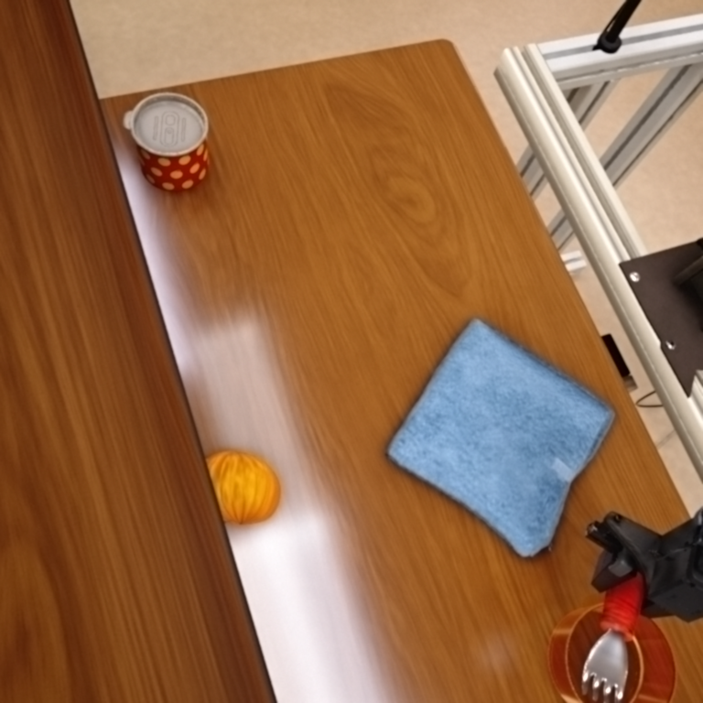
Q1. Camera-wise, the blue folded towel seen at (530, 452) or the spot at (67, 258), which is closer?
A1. The spot at (67, 258).

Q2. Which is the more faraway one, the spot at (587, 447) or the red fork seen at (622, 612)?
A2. The spot at (587, 447).

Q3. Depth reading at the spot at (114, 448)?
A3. ~44.0 cm.

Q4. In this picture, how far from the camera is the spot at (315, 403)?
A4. ~58.2 cm.

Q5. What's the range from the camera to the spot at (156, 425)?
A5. ~44.9 cm.

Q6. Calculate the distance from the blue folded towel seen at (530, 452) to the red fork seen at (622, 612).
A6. ~15.5 cm.

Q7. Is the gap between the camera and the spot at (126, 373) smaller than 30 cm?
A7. No.

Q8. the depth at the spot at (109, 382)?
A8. ~45.4 cm.

